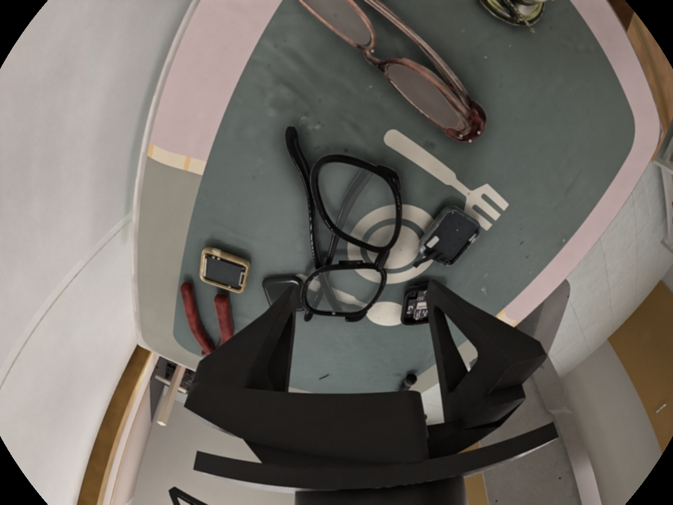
<question>In terms of distance from the camera, does the surface at (512, 109) exceed the red handled pliers @ (186, 293)? (Y/N)</question>
<answer>N</answer>
<question>Please tell me the depth of the gold watch case @ (214, 272) as seen from the camera. Report lengths in centimetres. Just the number.</question>
<answer>20.2</answer>
<question>I'd like to know the distance between the black glasses @ (355, 185) and the red handled pliers @ (186, 293). Report lengths in centimetres. Just the number.</question>
<answer>17.3</answer>
<question>Is the surface at (456, 307) less than 27 centimetres out from the lens? (Y/N)</question>
<answer>Y</answer>
<question>Give the depth of the surface at (406, 162) relative to the camera. Report lengths in centimetres. Just the number.</question>
<answer>16.0</answer>
